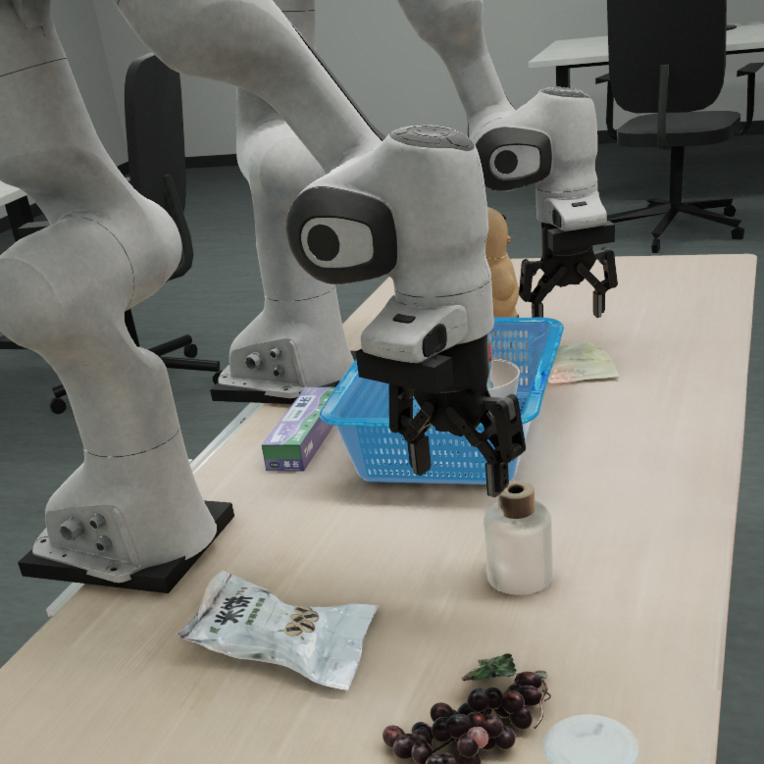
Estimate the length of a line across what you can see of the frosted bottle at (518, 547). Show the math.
Real size ≈ 6.8 cm
Edge pixels: (485, 549), (551, 547)
Size in the image = √((551 - 485)² + (549 - 547)²) = 66 px
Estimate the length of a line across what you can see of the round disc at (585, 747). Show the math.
Real size ≈ 7.9 cm
Edge pixels: (542, 747), (638, 747)
Size in the image = 638 - 542 = 96 px
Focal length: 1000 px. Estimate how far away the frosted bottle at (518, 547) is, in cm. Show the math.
Distance = focal length × real size / size in the image = 1000 × 6.8 / 66 = 103.0 cm
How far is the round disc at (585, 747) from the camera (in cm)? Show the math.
Distance = focal length × real size / size in the image = 1000 × 7.9 / 96 = 82.3 cm
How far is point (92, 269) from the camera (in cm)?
97.7
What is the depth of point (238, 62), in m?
0.883
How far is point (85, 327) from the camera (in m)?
0.985
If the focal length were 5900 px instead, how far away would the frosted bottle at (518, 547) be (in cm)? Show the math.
Distance = focal length × real size / size in the image = 5900 × 6.8 / 66 = 607.9 cm
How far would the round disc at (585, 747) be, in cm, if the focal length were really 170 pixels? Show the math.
Distance = focal length × real size / size in the image = 170 × 7.9 / 96 = 14.0 cm
